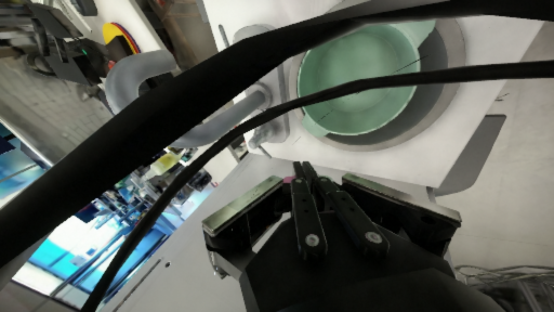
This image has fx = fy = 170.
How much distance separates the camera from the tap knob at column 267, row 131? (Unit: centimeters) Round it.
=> 24
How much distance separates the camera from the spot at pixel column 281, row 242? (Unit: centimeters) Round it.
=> 8
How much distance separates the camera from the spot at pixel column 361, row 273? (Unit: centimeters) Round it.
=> 6
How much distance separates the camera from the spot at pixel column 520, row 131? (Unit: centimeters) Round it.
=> 79
